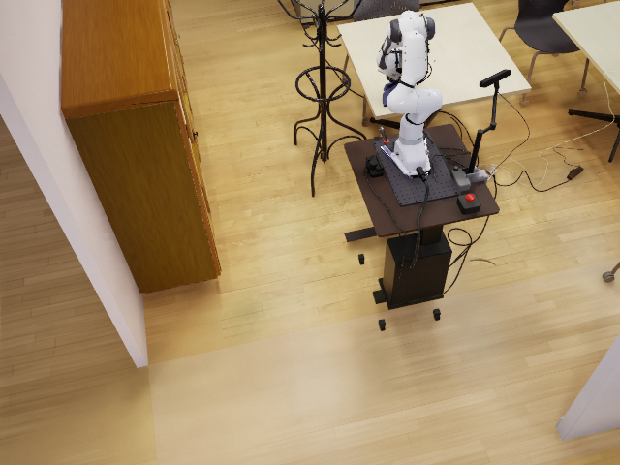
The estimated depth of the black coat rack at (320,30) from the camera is 3.46 m.
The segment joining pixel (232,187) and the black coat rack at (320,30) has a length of 1.22 m.
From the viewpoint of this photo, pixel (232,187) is 4.18 m away.
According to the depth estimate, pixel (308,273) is 3.73 m from the camera.
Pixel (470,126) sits 4.44 m from the camera.
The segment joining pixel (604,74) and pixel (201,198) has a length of 2.41 m.
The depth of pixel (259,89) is 4.79 m.
